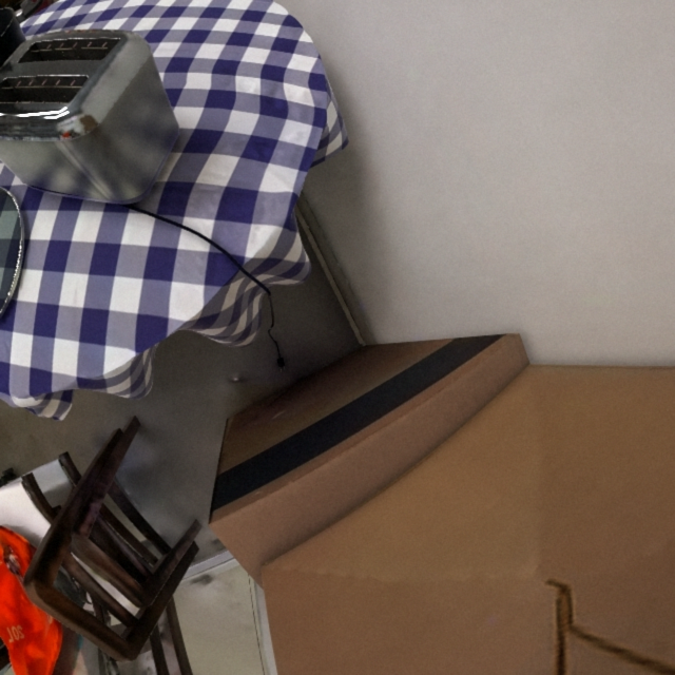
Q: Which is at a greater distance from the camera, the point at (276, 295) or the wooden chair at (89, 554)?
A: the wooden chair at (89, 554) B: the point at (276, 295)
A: B
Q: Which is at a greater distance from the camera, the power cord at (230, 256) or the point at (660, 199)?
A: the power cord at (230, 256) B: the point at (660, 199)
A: A
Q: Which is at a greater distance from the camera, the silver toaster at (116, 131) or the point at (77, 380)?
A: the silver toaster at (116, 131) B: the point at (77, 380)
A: B
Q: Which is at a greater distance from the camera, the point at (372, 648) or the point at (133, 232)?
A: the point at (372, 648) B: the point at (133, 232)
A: B
